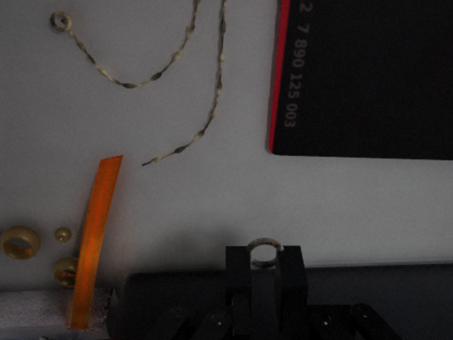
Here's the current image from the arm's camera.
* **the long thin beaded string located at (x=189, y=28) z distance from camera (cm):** 13.3
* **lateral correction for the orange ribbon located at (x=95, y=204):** left
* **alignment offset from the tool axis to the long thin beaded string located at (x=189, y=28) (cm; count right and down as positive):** -2.1, -6.6
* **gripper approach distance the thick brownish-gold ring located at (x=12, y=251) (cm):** 2.7
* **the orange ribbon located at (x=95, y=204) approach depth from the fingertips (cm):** 2.5
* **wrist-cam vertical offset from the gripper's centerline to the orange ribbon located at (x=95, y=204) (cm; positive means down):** -0.4
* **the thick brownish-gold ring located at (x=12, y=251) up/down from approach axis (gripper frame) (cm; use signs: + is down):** 1.8
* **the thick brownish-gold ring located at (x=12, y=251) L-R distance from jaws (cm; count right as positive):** -9.1
